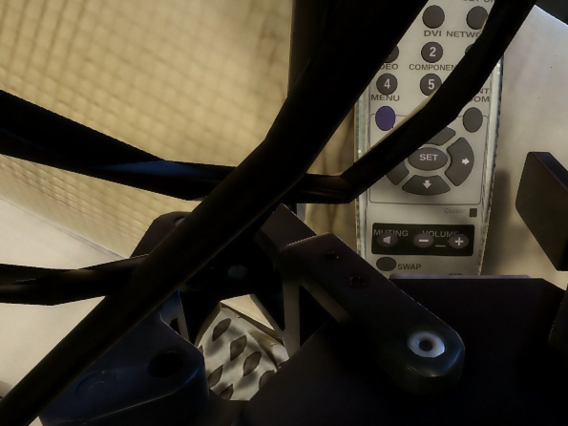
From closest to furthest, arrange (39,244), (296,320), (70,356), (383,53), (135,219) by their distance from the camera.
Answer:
(383,53) → (70,356) → (296,320) → (135,219) → (39,244)

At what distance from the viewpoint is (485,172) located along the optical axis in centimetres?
15.3

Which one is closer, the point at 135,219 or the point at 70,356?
the point at 70,356

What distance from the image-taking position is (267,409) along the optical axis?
2.80 inches

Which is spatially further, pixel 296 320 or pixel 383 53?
pixel 296 320

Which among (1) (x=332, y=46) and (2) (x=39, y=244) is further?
(2) (x=39, y=244)

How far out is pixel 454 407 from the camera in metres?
0.068

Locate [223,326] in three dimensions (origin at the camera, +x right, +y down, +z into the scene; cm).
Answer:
(-4.2, 8.1, 34.8)

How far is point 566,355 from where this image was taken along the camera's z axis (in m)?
0.068

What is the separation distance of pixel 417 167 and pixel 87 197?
5.88 inches

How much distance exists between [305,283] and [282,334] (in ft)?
0.088

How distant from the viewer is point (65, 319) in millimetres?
407

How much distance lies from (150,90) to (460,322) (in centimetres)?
14.4

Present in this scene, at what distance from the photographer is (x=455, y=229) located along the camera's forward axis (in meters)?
0.156

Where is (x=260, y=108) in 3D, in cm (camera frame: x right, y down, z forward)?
(-0.8, -3.8, 17.6)

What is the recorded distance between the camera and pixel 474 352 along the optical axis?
3.04 inches

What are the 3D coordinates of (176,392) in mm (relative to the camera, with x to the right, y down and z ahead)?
(-16, 26, 72)

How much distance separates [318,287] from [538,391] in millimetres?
39

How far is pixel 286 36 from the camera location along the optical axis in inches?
6.66

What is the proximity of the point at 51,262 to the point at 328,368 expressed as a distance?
15.07 inches

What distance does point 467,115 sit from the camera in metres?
0.150

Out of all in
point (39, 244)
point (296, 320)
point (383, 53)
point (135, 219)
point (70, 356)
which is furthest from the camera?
point (39, 244)
